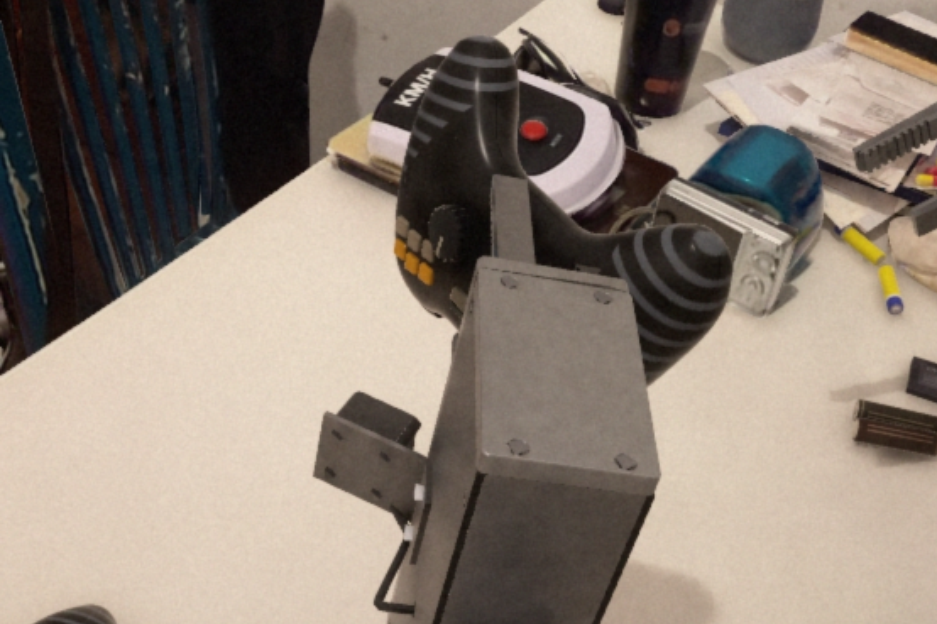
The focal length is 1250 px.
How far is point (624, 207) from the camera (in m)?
0.828
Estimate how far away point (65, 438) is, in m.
0.621
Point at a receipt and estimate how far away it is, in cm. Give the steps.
Pixel: (860, 65)
Endpoints: (844, 68), (931, 85)
Apparent size = sqrt((931 - 844)**2 + (85 - 68)**2) = 89 px
Physical size ~ 6.7 cm
Distance = focal length * physical size / apparent size = 1250 * 6.7 / 89 = 94.1 cm
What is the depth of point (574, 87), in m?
0.902
